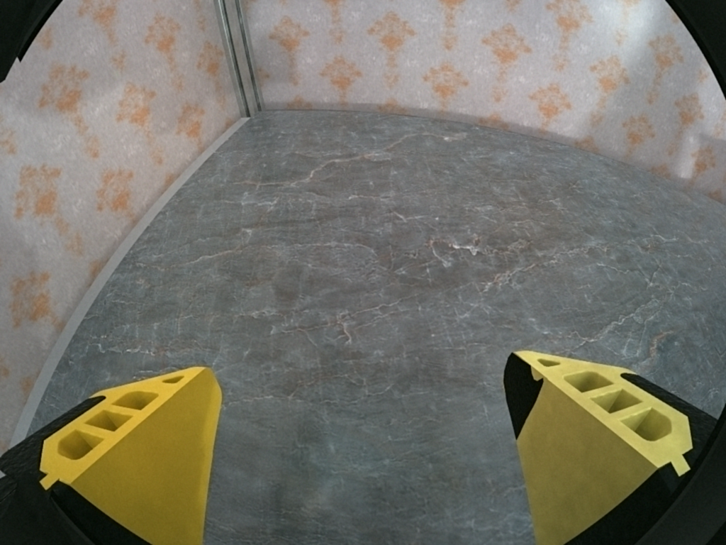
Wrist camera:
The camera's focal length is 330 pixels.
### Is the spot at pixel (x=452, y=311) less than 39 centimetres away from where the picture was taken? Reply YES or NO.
YES

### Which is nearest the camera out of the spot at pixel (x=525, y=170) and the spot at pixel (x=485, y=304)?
The spot at pixel (x=485, y=304), by the look of it.

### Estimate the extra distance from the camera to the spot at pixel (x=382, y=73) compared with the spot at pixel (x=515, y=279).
Around 16.6 centimetres, I think.

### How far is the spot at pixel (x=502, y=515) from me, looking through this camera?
Estimated at 12.3 centimetres.

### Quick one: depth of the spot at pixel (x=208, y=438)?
That's 8.5 centimetres.

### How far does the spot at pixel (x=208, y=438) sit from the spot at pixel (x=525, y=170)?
34.0 centimetres or so.

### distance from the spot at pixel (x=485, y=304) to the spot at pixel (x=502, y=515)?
~13.0 centimetres

